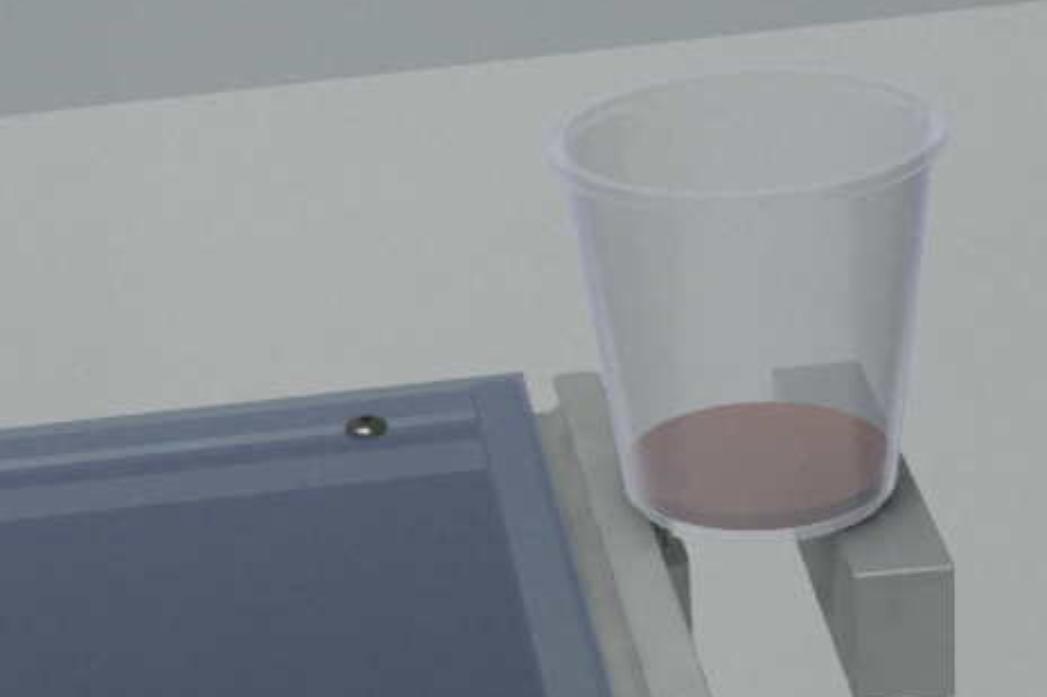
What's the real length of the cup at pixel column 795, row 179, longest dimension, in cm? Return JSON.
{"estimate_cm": 10.1}
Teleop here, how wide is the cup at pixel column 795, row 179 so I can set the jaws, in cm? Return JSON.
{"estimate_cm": 6.3}
